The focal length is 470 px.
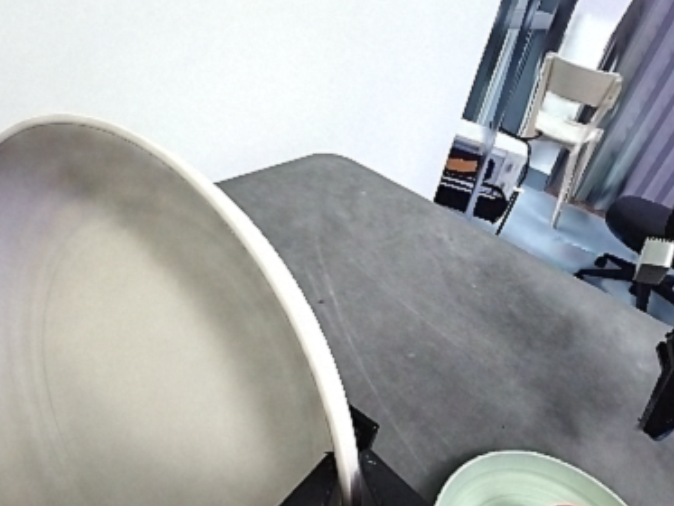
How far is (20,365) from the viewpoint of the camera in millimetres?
214

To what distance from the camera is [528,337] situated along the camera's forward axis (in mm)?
562

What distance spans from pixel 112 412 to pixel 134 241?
7.2 cm

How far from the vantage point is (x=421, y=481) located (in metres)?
0.37

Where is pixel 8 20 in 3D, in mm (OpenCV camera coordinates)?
(-284, -198, 464)

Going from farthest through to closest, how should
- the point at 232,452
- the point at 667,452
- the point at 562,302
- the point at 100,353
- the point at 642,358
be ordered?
the point at 562,302
the point at 642,358
the point at 667,452
the point at 100,353
the point at 232,452

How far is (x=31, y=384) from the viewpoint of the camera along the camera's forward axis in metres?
0.21

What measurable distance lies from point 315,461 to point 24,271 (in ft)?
0.48

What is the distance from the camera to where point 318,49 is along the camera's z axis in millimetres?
792

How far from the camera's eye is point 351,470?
102 millimetres

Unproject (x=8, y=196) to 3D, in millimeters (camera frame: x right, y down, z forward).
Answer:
(-117, -19, 183)

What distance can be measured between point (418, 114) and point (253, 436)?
1111mm

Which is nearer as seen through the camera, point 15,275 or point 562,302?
point 15,275

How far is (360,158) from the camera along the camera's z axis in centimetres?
104.7

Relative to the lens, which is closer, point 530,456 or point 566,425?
point 530,456

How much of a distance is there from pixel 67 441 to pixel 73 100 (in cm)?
43.1

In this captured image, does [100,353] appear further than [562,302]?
No

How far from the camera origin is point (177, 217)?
0.15 m

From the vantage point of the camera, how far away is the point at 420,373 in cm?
47.8

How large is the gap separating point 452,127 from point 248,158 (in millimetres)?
784

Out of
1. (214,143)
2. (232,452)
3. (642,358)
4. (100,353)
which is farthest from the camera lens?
(214,143)

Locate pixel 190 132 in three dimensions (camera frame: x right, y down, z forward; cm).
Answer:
(-19.1, -15.4, 66.9)

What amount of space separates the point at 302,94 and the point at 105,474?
2.314 feet
